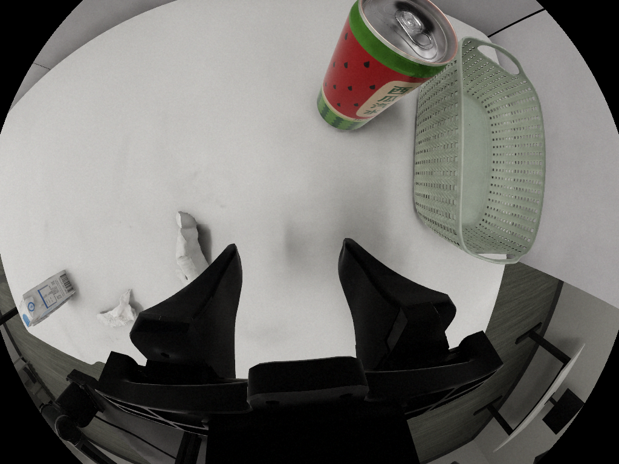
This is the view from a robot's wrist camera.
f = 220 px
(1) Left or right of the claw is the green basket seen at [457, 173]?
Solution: right
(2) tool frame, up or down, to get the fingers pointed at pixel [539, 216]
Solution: up
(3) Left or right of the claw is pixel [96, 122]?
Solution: left
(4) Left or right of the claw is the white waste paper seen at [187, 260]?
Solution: left
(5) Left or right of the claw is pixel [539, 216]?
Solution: right
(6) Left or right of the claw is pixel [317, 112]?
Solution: right
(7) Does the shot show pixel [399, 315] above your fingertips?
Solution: no
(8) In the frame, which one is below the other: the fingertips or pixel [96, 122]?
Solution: the fingertips
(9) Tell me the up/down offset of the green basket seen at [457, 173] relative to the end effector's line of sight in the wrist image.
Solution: 0.043 meters up
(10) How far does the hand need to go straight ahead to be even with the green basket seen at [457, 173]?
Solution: 0.027 meters
